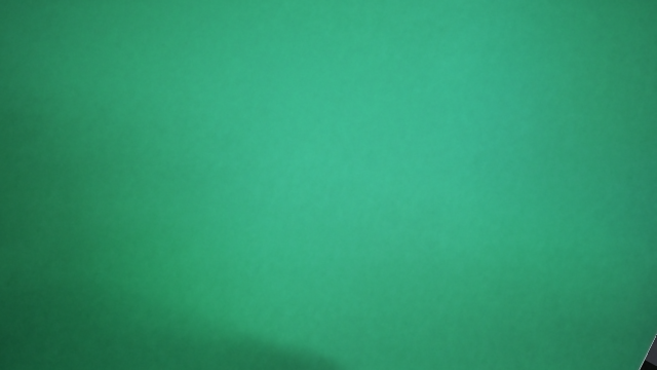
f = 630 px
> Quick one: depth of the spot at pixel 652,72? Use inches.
11.1 inches
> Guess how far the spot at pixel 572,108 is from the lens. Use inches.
11.0 inches
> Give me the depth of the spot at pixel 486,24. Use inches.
11.0 inches
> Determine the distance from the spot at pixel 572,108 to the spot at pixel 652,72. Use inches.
1.6 inches
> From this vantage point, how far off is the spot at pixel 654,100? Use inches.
11.1 inches
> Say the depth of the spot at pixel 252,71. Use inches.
10.6 inches
